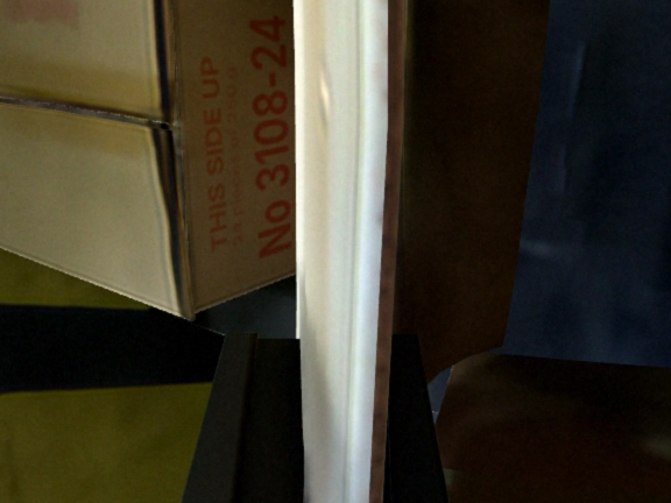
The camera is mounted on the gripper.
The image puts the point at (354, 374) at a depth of 66 mm.
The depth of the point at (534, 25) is 454 mm.
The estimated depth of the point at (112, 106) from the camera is 576 mm.
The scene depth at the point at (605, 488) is 387 mm.
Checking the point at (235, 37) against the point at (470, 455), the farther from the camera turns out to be the point at (235, 37).
